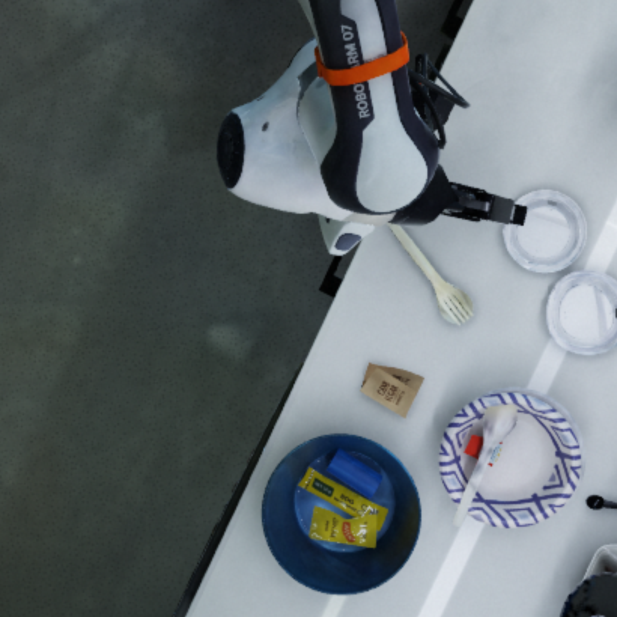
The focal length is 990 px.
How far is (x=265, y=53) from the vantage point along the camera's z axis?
200.6 cm

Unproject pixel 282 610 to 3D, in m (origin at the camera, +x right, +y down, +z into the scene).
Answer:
(-0.030, 0.351, 1.179)

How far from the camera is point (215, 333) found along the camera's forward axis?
2049 millimetres

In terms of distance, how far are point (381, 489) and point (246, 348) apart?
36.34 inches

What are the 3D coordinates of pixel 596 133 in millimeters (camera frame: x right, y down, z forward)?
(327, -199, 1108)

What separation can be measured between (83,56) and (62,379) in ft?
2.19

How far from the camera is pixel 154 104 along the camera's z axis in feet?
6.68

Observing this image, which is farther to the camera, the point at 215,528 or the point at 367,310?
the point at 215,528

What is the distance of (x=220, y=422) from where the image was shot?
2058mm

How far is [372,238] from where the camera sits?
1143 mm

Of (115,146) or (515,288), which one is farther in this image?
(115,146)

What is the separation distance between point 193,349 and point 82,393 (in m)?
0.25

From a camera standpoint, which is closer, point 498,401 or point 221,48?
point 498,401

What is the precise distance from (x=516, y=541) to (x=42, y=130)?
1.37m

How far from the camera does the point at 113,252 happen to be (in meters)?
2.06

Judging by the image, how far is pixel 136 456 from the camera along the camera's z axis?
208.2cm

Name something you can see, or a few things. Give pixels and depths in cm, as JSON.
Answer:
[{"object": "dark blue bowl", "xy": [370, 563], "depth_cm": 113.1}, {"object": "white cup lid", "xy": [553, 252], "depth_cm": 111.9}, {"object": "blue cylinder", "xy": [348, 464], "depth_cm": 112.9}]

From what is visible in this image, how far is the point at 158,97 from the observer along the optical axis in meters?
2.04
